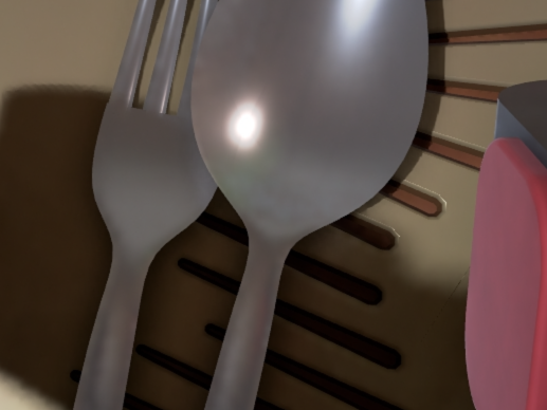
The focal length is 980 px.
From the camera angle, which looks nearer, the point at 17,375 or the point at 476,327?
the point at 476,327

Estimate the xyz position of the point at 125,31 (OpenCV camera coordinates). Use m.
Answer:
(-0.029, -0.034, 0.192)

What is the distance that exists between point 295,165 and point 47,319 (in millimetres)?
55

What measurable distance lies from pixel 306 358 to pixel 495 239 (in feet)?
0.253

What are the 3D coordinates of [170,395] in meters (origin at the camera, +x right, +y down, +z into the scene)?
(-0.019, 0.035, 0.179)

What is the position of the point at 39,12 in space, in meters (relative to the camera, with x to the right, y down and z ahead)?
(-0.047, -0.038, 0.193)

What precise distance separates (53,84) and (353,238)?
6.6 centimetres

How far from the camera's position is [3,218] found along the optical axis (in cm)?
18.5

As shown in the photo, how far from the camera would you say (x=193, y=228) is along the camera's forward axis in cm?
18.5

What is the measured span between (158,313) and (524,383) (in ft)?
0.314

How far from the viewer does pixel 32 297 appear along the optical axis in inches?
7.16

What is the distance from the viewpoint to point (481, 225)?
0.385 feet

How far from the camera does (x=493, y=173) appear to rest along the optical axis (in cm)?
11.2

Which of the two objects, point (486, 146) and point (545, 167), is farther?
point (486, 146)

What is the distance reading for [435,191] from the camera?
0.616 ft

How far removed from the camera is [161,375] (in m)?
0.180

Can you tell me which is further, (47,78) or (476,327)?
(47,78)

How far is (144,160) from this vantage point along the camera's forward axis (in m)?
0.183

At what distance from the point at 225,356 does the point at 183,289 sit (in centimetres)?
2.1

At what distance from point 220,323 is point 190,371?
0.011 m

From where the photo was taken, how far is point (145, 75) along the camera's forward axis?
0.191 metres
